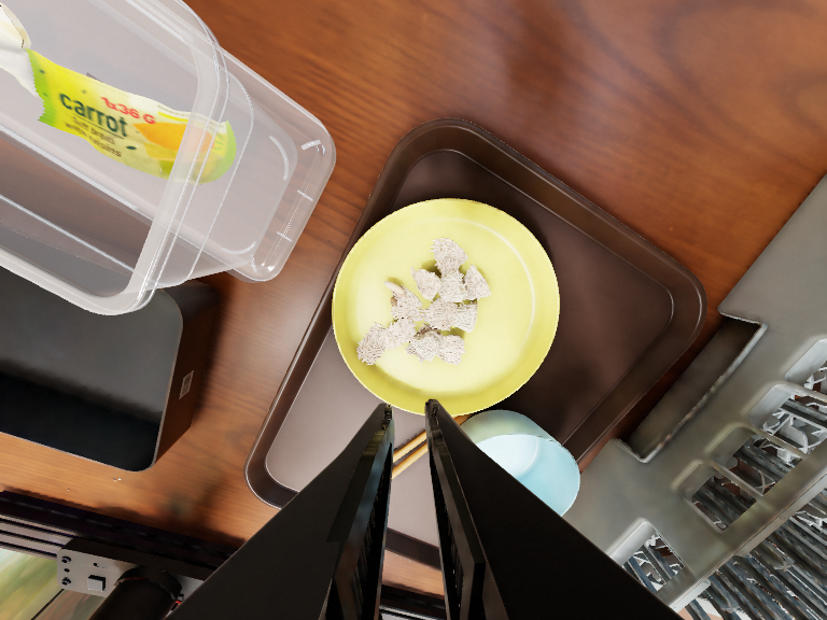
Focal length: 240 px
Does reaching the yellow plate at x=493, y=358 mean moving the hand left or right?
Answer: Right.
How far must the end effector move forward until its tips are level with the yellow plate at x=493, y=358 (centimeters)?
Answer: 12.0 centimeters.
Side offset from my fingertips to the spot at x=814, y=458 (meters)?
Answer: 0.251 meters right.
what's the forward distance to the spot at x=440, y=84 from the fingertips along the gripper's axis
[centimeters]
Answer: 15.0 centimeters.
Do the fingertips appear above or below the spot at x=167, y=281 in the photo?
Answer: Below.
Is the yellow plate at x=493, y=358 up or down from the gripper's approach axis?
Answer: Down.
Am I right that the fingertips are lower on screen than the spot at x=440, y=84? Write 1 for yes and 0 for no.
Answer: 1.
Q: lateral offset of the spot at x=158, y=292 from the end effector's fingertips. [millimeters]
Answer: 222 millimeters left.
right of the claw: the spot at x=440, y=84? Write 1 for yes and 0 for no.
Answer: 1
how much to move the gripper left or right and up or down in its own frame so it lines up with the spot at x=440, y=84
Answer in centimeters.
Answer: 2.7 centimeters right, 16.2 centimeters up.
